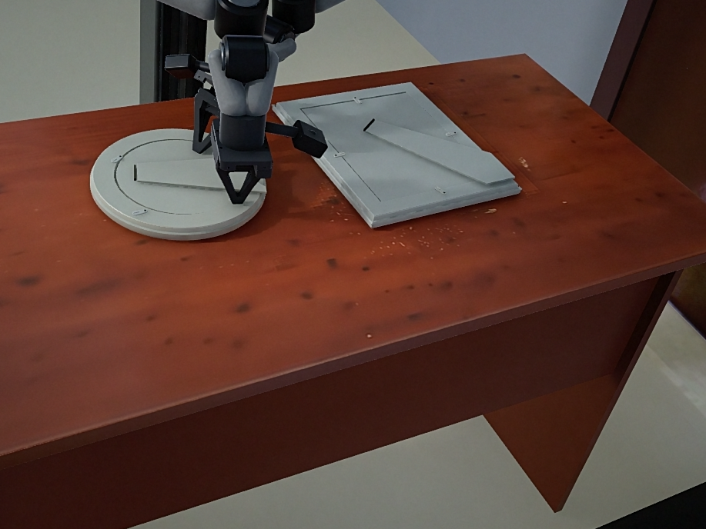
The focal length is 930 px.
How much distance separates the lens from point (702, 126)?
7.400 ft

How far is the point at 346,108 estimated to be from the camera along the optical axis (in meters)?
1.483

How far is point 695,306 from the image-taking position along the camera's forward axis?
7.822 feet

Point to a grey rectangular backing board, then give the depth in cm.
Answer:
(399, 157), 139.7 cm

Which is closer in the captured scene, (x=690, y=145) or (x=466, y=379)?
(x=466, y=379)

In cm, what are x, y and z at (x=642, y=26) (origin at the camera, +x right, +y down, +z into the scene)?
(73.3, -60.4, 234.6)

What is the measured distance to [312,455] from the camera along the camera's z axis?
4.480ft

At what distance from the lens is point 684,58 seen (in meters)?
2.264

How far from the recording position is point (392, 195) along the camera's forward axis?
1319mm

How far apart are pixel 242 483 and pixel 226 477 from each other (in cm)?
3.7

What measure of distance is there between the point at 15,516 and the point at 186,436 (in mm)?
227

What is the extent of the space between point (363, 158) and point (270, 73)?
10.89 inches

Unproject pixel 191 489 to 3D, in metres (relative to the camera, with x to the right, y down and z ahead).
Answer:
(-0.223, 0.311, 1.279)

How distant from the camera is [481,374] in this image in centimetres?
144.0

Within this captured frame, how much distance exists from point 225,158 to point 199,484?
1.506 feet

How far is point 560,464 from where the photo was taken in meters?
1.841

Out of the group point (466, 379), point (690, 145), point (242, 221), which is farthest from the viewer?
point (690, 145)

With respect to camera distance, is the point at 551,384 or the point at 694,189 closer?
the point at 551,384
